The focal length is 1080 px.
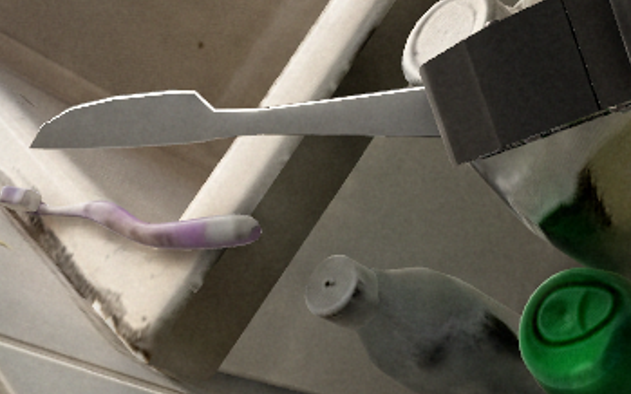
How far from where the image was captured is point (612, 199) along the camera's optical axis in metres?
0.419

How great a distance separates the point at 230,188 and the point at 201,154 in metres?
0.465

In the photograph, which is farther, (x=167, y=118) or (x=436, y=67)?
(x=167, y=118)

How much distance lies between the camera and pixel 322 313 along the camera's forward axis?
47.8 cm

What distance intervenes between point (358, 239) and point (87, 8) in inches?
18.97

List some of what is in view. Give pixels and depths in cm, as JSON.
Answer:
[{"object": "grey knife", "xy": [113, 114], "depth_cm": 38.8}]

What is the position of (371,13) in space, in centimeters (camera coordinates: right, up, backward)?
(2.4, 7.7, -46.0)

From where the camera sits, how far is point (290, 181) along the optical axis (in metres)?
0.471

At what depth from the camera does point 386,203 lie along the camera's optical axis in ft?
1.732

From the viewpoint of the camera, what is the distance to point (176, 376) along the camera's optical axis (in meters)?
0.478

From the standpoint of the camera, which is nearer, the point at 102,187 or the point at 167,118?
the point at 167,118

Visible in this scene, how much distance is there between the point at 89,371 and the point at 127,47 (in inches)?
22.64

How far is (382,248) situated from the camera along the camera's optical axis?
1.791ft

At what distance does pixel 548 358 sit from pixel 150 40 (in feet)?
2.046

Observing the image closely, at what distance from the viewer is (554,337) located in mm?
424

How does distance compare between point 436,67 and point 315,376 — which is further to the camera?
point 315,376

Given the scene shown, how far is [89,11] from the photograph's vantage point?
36.51 inches

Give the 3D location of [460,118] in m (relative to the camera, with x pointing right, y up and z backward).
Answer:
(0.036, 0.019, -0.265)
